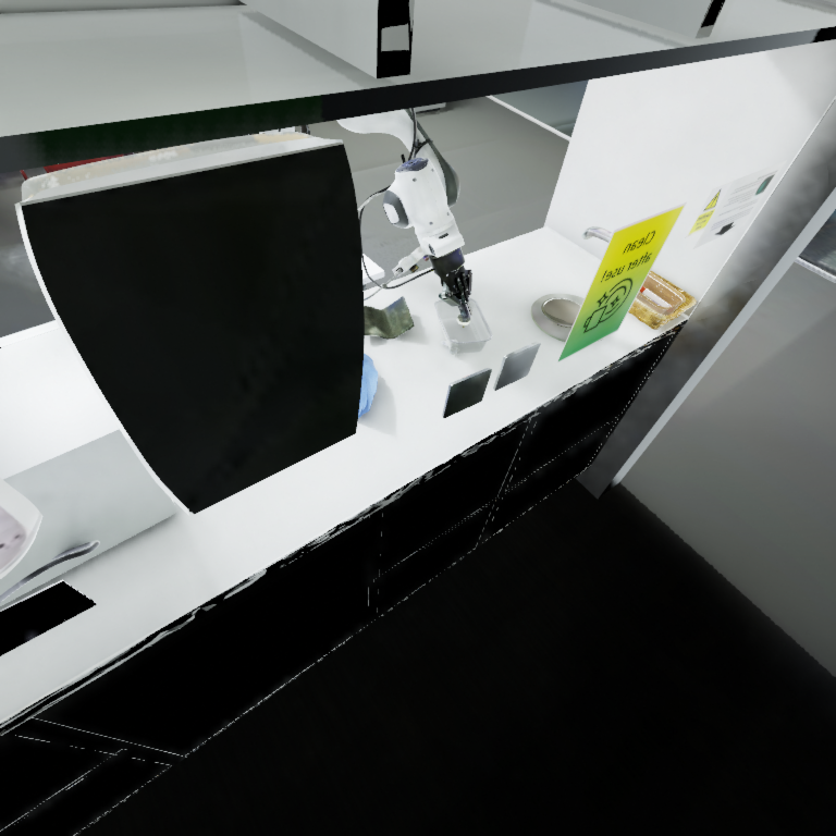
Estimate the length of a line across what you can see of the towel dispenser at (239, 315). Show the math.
Actual span ~ 26.0 cm
Edges: (75, 354), (363, 287)
Apparent span = sqrt((363 - 75)**2 + (354 - 287)**2) = 296 px
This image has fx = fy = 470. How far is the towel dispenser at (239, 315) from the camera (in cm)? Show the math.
Distance from the camera = focal length * actual span / apparent span = 470 * 26.0 / 296 = 41.3 cm
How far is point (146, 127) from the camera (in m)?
0.296
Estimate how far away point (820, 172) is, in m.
0.996
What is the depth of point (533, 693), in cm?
151.2
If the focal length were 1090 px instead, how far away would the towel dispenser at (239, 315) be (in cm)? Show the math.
Distance from the camera = focal length * actual span / apparent span = 1090 * 26.0 / 296 = 95.7 cm
